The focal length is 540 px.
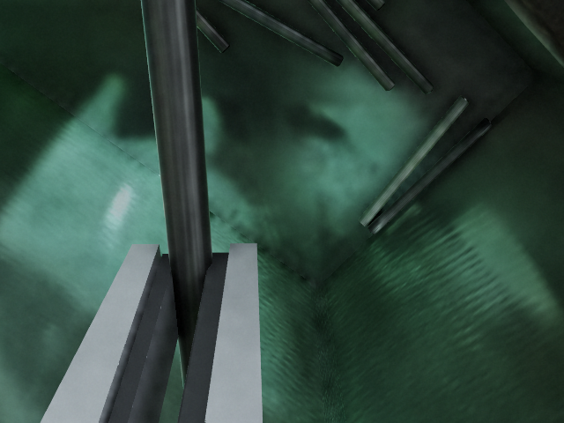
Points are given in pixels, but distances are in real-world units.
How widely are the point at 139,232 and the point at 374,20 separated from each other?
15.4 centimetres

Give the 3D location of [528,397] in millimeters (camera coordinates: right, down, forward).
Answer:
(84, 63, 182)

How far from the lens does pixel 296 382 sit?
10.00 inches

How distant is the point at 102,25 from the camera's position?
0.867 feet

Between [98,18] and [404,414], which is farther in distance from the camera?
[98,18]

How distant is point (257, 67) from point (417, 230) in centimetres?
12.0

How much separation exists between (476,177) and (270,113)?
111 millimetres

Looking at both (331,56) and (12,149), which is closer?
(12,149)

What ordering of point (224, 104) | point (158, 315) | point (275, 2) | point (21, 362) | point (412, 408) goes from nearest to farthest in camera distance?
point (158, 315) < point (21, 362) < point (412, 408) < point (275, 2) < point (224, 104)

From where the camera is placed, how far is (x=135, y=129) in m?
0.29

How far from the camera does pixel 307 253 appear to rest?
325mm

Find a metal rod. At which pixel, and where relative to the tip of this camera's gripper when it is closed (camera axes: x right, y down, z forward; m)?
[174, 85], offset (0.000, -0.026, -0.020)

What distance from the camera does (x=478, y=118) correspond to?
0.29 metres

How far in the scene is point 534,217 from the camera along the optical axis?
22.4cm

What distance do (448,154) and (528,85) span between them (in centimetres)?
5.2

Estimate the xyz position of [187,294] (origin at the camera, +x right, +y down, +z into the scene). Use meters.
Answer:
(-0.014, 0.012, 0.078)

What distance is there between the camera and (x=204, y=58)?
0.893ft

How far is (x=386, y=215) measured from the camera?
0.31m
